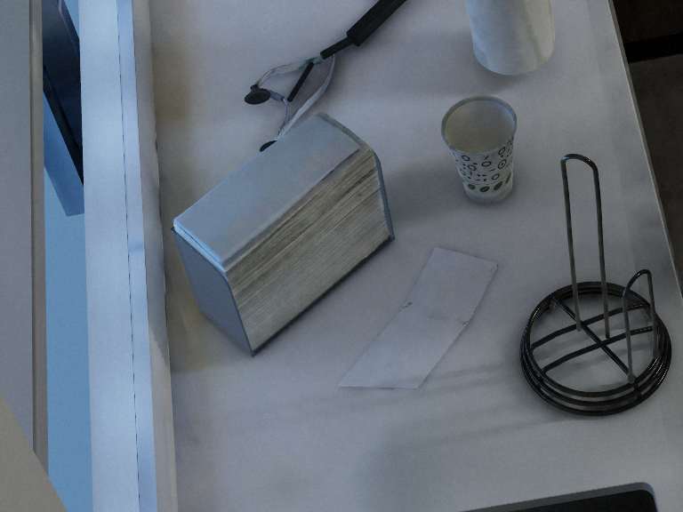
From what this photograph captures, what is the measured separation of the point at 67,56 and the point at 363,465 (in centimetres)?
75.6

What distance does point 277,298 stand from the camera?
228.2cm

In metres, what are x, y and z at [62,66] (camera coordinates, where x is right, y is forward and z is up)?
(-0.369, 2.641, 0.252)

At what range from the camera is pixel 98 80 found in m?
2.470

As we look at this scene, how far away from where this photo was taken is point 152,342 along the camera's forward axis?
2.241 metres

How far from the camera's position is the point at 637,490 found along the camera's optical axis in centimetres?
216.2

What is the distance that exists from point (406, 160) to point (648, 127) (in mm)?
1176

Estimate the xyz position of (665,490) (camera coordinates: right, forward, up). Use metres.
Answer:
(0.346, 2.128, -0.250)

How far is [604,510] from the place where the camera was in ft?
7.189

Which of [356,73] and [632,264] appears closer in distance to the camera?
[632,264]

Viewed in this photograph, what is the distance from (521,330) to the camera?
227.6 centimetres

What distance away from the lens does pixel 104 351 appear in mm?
2225

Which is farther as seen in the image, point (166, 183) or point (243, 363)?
point (166, 183)

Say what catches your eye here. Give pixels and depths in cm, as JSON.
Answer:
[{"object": "white napkin", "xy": [412, 362], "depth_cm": 227.1}, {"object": "rectangular block", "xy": [231, 201], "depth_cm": 221.5}, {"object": "black wire paper towel holder", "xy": [556, 296], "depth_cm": 225.5}]

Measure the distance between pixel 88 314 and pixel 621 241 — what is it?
623 mm

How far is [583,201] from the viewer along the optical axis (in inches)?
93.31

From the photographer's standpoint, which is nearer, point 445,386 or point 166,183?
point 445,386

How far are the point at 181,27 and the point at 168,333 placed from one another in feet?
1.612
